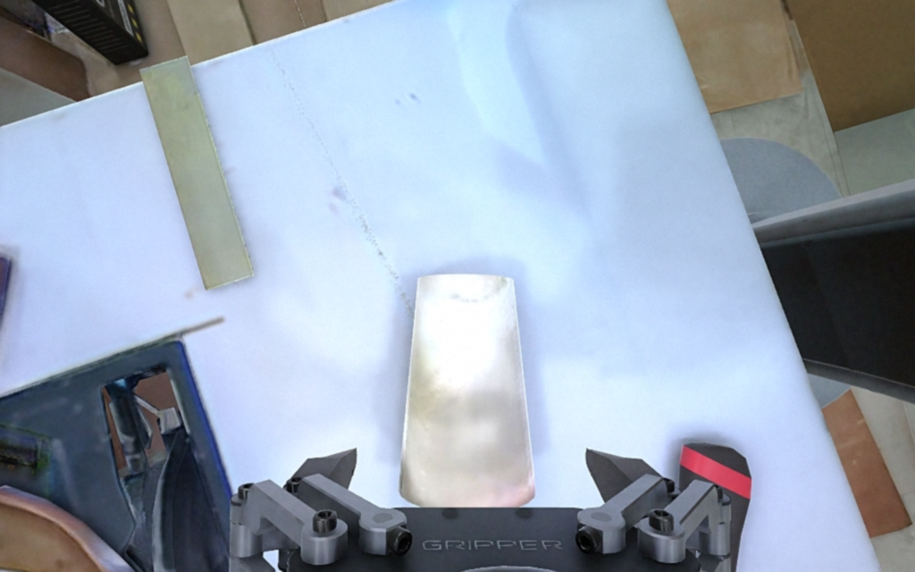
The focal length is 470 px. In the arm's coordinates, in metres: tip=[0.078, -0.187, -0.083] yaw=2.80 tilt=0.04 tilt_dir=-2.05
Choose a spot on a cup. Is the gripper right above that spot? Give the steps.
Cup: at (466, 412)
Going straight down, the gripper lands at: (468, 438)
Offset right in the picture: about -0.001 m
Offset up in the picture: about 0.012 m
Picture right, in the arm's axes = (cos(yaw), sin(yaw)) = (cos(2.80), sin(2.80)) = (-0.942, 0.335)
Picture up, in the arm's axes = (-sin(yaw), cos(yaw)) = (-0.335, -0.942)
Move = offset right * picture right + offset up * picture up = -0.001 * (-0.942, 0.335) + 0.012 * (-0.335, -0.942) = (-0.003, -0.012) m
Goal = tip + move = (0.078, -0.187) + (-0.003, -0.012) = (0.075, -0.199) m
Length of the move = sqrt((-0.003)^2 + (-0.012)^2) = 0.012 m
Lined up (within 0.02 m)? 0.012 < 0.02, so yes
